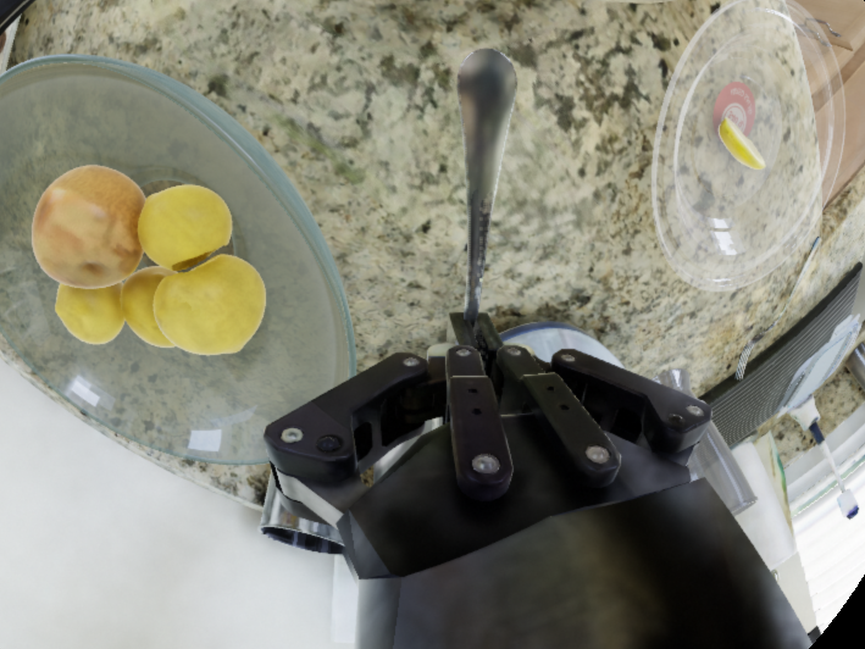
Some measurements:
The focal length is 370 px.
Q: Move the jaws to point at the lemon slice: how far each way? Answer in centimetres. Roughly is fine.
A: Move the gripper 21 centimetres to the right and 10 centimetres up.
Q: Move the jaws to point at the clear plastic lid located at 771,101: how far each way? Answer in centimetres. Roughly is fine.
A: Move the gripper 25 centimetres to the right and 16 centimetres up.
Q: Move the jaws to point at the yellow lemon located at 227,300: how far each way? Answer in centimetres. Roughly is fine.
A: Move the gripper 13 centimetres to the left and 0 centimetres up.
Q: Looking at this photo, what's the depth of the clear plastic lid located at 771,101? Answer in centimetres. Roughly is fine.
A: Roughly 16 centimetres.
